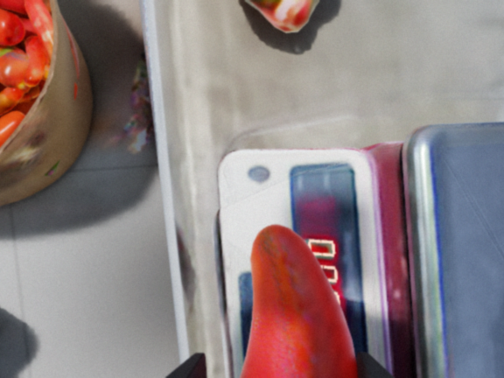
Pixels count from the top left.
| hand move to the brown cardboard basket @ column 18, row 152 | left 26.6cm, then up 1.7cm, then forward 27.0cm |
